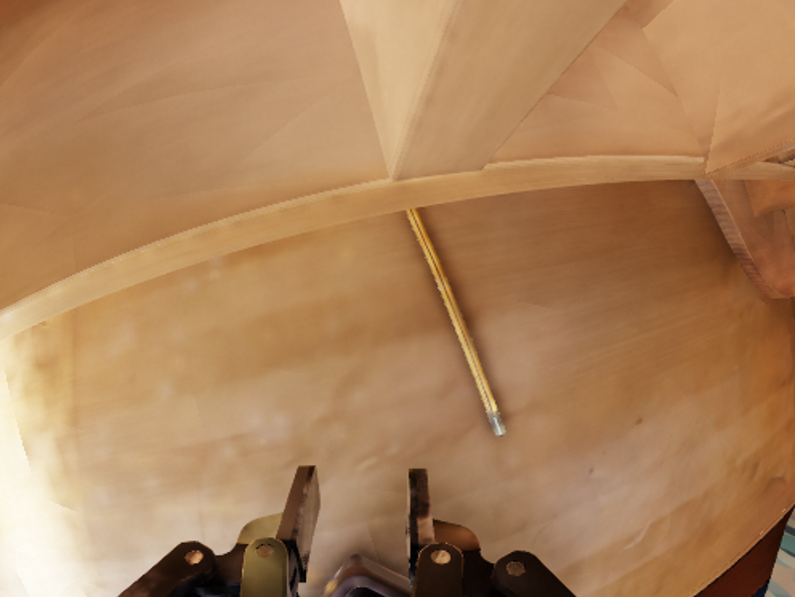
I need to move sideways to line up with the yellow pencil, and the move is 3.9 cm right.
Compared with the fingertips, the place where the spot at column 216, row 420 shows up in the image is higher.
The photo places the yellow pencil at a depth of 22.4 cm.
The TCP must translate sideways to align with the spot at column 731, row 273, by 32.0 cm right.
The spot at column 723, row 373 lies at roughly 26.3 cm from the camera.
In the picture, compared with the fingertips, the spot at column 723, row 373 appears higher.
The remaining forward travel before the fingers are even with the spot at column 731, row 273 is 15.7 cm.
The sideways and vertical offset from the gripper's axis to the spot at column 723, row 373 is 30.2 cm right and 1.4 cm down.
